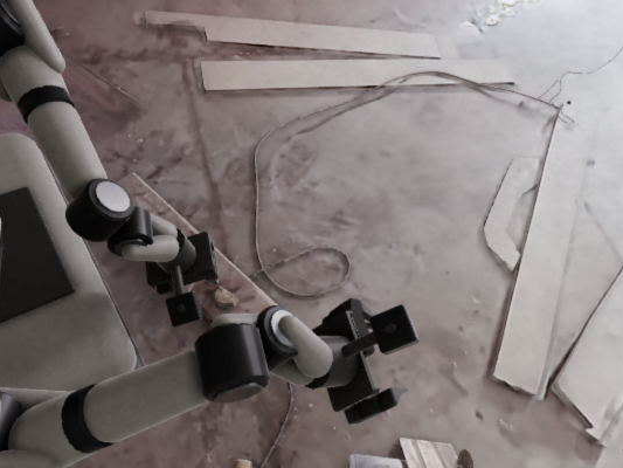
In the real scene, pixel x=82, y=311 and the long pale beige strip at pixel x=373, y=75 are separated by 93.3 cm, point to point.
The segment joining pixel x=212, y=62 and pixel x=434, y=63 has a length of 59.4 cm.
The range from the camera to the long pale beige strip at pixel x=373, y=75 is 137.4 cm.
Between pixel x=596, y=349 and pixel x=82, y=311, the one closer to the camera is pixel x=82, y=311.
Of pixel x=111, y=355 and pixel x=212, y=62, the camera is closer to pixel x=111, y=355.
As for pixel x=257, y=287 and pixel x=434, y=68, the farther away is pixel x=434, y=68.
